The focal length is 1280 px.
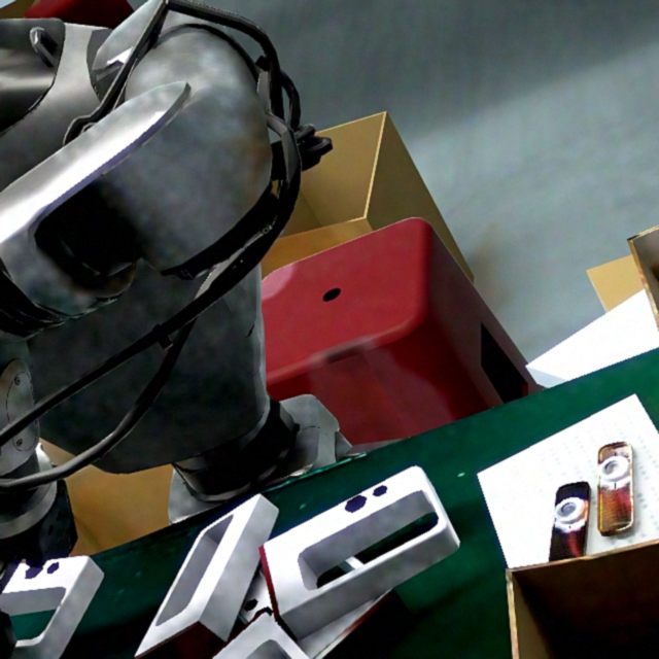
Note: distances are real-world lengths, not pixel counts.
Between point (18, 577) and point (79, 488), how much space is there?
1335 millimetres

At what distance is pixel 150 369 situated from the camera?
0.809m

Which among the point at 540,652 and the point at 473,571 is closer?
the point at 540,652

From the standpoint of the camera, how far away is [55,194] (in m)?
0.517

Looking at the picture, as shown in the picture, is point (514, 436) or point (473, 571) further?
point (514, 436)

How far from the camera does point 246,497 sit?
826mm

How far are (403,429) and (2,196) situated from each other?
1111mm

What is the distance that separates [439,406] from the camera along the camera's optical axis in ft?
5.228

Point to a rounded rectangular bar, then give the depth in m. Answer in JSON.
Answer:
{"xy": [615, 458], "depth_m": 0.675}

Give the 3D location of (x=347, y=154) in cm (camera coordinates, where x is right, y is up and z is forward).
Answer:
(3.3, 32.1, 235.6)

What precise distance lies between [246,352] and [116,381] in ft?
0.279

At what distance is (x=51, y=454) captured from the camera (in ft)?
8.189

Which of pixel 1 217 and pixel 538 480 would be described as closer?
pixel 1 217

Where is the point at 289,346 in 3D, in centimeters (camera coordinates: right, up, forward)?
(-5.1, -2.2, 163.4)

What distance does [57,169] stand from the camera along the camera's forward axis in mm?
526

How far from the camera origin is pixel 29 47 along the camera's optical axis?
724mm

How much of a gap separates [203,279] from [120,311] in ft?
0.175

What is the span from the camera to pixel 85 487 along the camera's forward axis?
81.61 inches
